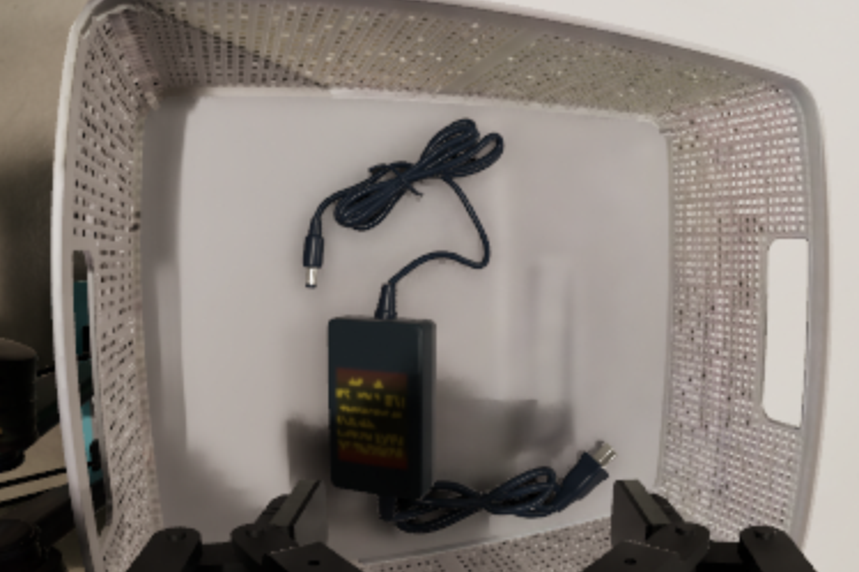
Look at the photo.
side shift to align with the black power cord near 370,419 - 47mm to the left.
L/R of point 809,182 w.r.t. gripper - Right.
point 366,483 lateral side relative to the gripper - Left.
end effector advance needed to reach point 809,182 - 137mm.
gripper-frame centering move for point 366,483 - 51mm to the left, 39mm down.
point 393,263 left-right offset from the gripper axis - 39mm to the left.
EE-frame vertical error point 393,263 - 70mm up.
